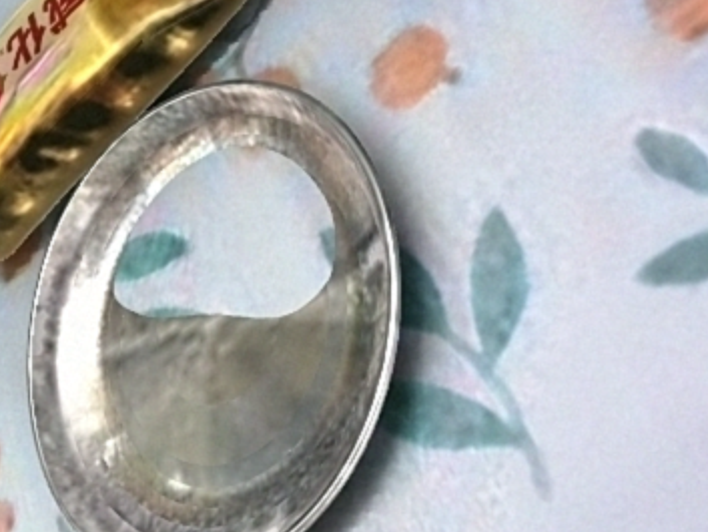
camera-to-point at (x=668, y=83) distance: 18.1 centimeters
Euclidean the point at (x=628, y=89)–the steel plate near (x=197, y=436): 14.4 centimeters
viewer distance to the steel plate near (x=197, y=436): 23.4 centimeters
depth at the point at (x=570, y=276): 18.5 centimeters
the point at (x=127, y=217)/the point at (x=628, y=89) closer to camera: the point at (x=628, y=89)
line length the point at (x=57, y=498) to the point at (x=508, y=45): 17.7 centimeters
